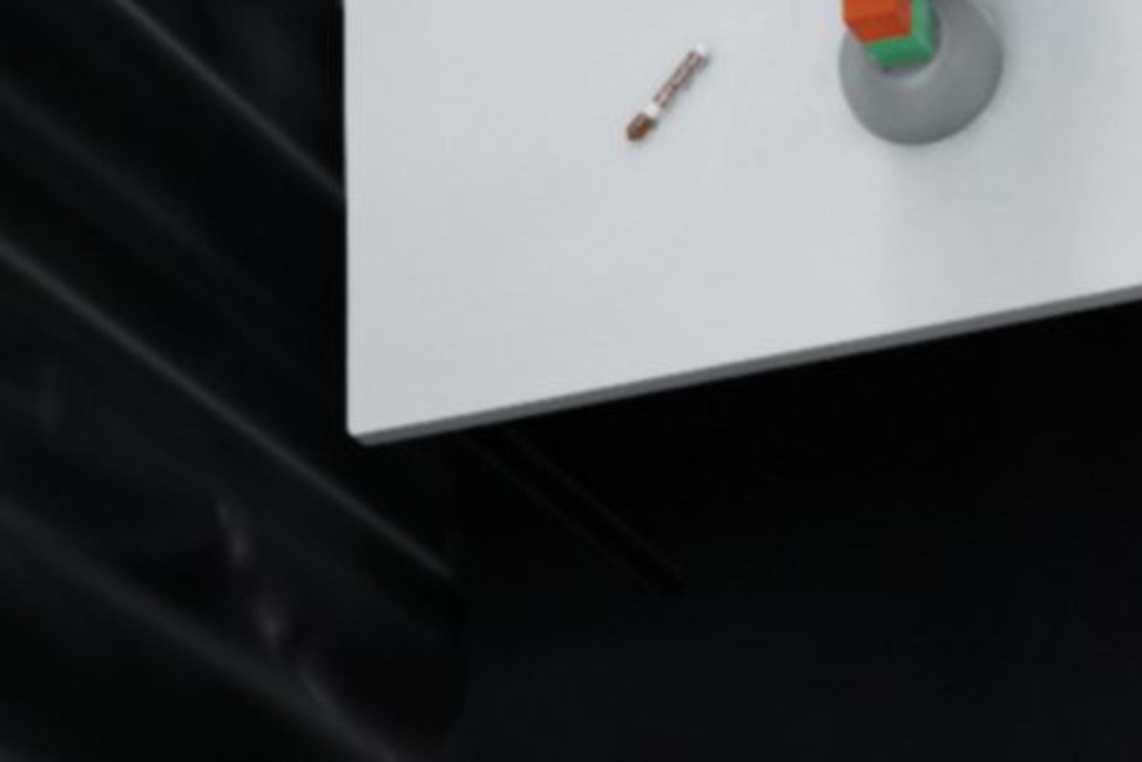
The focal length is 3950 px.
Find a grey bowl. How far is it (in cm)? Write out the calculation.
Pixel: (884, 97)
Opposite edges: (855, 116), (989, 15)
Size in pixels = sqrt((989 - 855)^2 + (116 - 15)^2) = 168 px
Real size ≈ 16.9 cm
Distance from the camera = focal length * real size / size in pixels = 3950 * 16.9 / 168 = 397.4 cm
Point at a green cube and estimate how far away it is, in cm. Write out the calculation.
Pixel: (922, 41)
Opposite edges: (886, 65), (929, 10)
Size in pixels = sqrt((929 - 886)^2 + (65 - 10)^2) = 70 px
Real size ≈ 6.9 cm
Distance from the camera = focal length * real size / size in pixels = 3950 * 6.9 / 70 = 389.4 cm
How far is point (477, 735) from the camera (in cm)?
474.6
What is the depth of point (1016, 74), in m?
3.965
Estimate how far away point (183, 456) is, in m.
4.180
